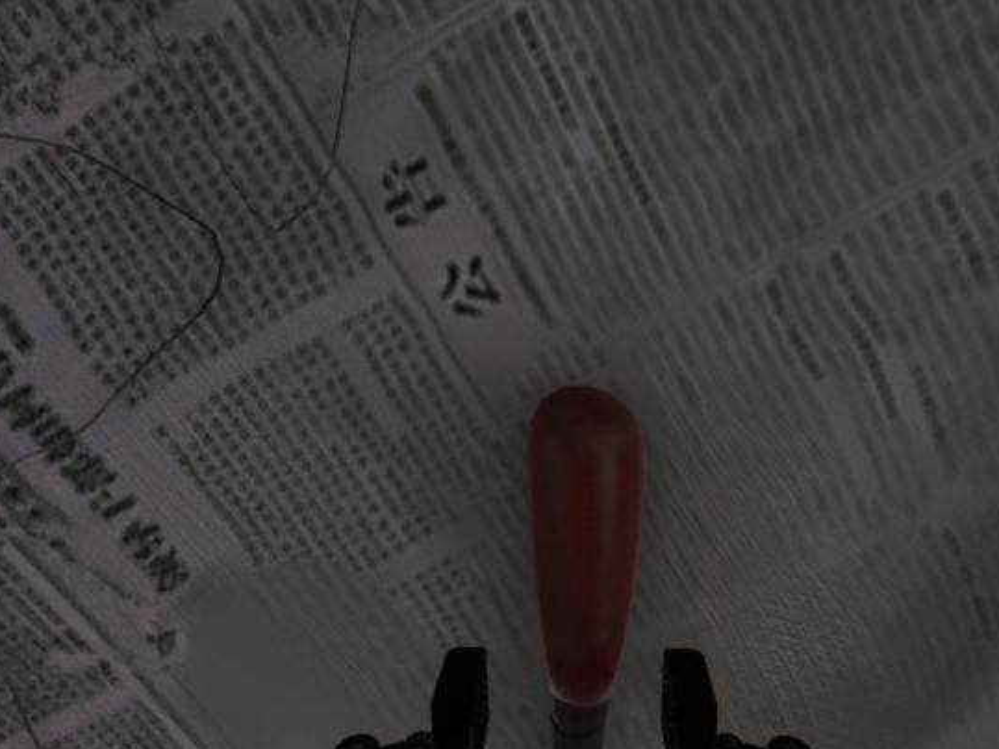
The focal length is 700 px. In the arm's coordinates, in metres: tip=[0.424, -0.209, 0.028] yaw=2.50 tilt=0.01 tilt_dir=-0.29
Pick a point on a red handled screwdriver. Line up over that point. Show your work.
Red handled screwdriver: pixel (590, 492)
Spot straight below the gripper: (575, 667)
Gap right in the image ≈ 0.002 m
Gap up in the image ≈ 0.042 m
Image right, in the arm's axes = (cos(yaw), sin(yaw)) = (cos(2.50), sin(2.50)) = (-0.801, 0.598)
Image up, in the arm's axes = (-sin(yaw), cos(yaw)) = (-0.598, -0.801)
Move = gap right * image right + gap up * image up = 0.002 * (-0.801, 0.598) + 0.042 * (-0.598, -0.801) = (-0.027, -0.032) m
Target = tip + move = (0.424, -0.209) + (-0.027, -0.032) = (0.397, -0.241) m
Distance to move = sqrt((-0.027)^2 + (-0.032)^2) = 0.042 m
Already lined up (within 0.02 m)? 0.042 >= 0.02, so no
